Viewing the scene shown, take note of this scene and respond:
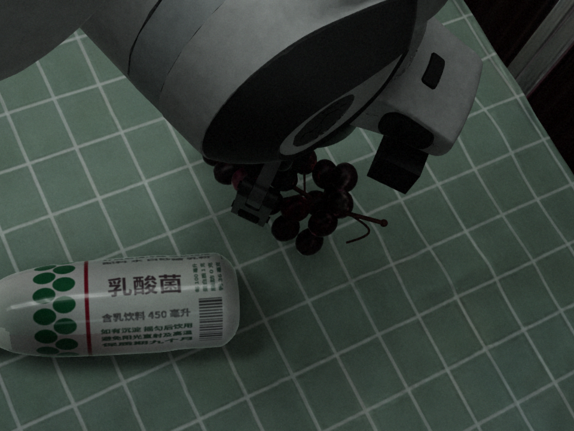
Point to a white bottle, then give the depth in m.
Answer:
[133,310], 0.587 m

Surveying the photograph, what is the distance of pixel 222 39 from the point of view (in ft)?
1.05

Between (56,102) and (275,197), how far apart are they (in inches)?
10.62

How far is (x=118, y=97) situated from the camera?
0.72m

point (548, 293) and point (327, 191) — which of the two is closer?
point (327, 191)

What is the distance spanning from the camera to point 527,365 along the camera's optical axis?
0.69 metres

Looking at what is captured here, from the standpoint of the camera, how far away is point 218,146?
346 mm

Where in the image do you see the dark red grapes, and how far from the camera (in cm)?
[288,225], 61.9 cm

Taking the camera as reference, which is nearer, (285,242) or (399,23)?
(399,23)

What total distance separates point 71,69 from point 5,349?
0.24 m

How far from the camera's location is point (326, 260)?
69.7 cm

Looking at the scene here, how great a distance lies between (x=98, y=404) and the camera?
621mm

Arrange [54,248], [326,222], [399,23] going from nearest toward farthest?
[399,23] → [326,222] → [54,248]

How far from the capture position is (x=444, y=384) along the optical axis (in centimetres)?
67.6

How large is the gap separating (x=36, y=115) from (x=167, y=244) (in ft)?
0.50

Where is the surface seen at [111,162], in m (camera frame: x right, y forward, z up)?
(-0.142, 0.697, 0.043)

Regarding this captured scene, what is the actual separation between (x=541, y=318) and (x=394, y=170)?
0.30m

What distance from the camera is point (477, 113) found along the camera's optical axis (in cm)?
77.7

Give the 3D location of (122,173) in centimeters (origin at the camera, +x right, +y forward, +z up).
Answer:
(-13.3, 69.5, 3.3)
